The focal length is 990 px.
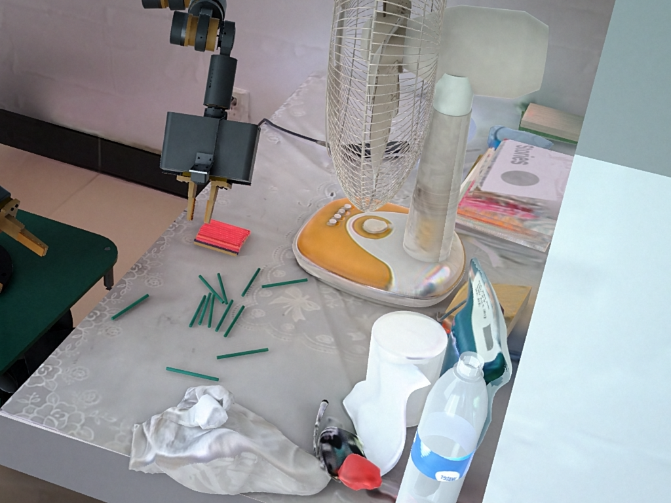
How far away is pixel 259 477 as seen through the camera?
46.76 inches

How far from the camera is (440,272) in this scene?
154.1 cm

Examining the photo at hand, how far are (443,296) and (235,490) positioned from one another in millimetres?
495

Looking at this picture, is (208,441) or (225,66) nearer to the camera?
(208,441)

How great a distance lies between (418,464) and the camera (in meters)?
1.11

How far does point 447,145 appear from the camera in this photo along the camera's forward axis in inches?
56.63

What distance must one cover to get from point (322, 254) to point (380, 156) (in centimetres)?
21.8

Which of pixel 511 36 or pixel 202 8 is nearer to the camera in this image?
pixel 511 36

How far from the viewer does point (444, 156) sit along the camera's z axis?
4.750 ft

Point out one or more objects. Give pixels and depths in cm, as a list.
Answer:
- clear bottle (446, 443): 107.1 cm
- grey towel (210, 420): 120.0 cm
- table fan (500, 54): 135.9 cm

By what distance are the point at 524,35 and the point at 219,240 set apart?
0.58m

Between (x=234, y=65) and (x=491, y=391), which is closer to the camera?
(x=491, y=391)

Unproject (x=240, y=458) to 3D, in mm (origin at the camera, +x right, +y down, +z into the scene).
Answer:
(-112, 245, 1172)

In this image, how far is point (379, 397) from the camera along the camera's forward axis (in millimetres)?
1290

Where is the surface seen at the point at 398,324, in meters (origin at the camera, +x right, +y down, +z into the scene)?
(0.082, 0.096, 1.304)

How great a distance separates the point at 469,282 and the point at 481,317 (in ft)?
0.24

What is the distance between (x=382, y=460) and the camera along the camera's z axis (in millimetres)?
1252

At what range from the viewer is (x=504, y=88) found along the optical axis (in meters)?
1.39
